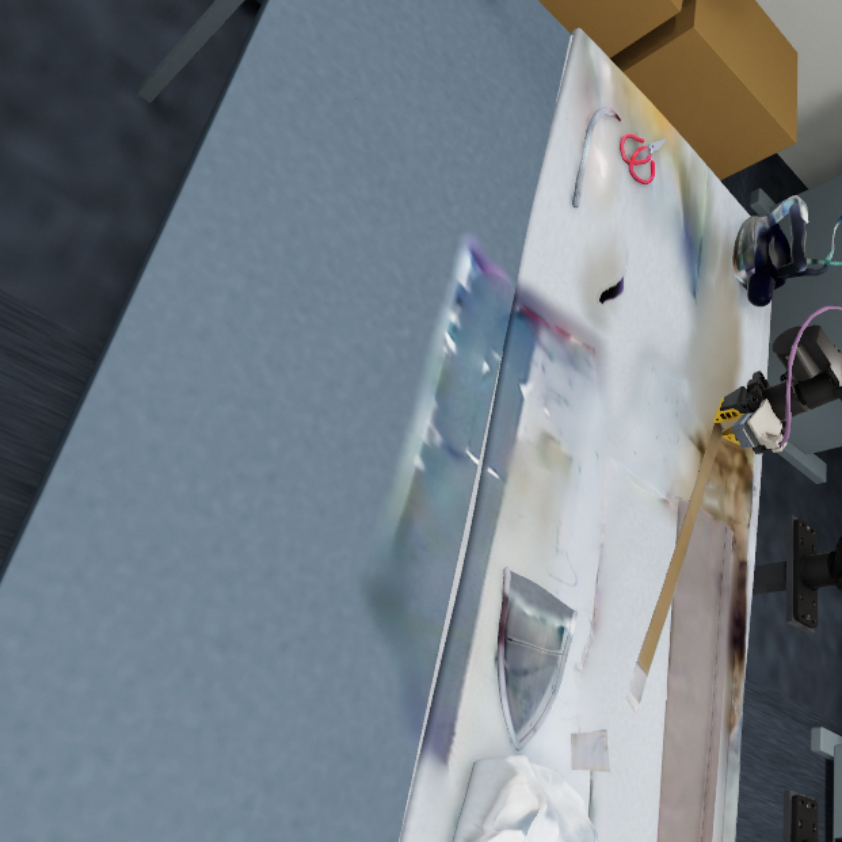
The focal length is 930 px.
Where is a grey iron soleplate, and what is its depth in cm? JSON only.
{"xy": [533, 609], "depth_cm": 124.4}
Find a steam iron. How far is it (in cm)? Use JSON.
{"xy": [764, 239], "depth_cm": 185.7}
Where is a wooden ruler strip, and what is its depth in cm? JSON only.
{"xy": [635, 688], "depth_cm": 100.9}
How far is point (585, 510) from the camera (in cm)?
137.0
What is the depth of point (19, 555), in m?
0.819
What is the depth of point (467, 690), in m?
1.133
